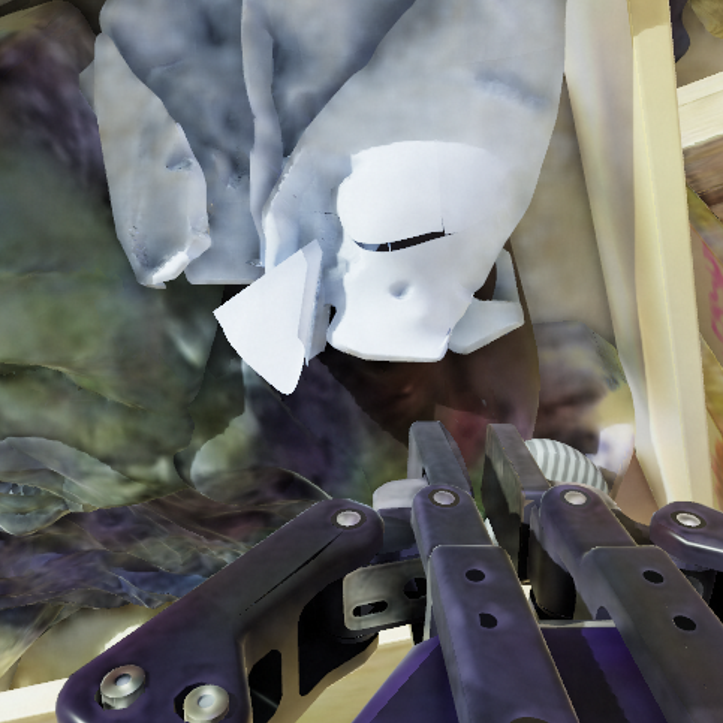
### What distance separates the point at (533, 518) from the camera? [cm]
Approx. 13.1 cm.

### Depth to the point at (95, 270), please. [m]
Approx. 0.297 m.

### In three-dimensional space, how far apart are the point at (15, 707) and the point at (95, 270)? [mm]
Approx. 280 mm.

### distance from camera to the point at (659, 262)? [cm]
Approx. 28.0 cm.

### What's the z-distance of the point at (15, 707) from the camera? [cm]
Approx. 40.4 cm.

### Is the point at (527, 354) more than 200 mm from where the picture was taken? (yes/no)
Yes.

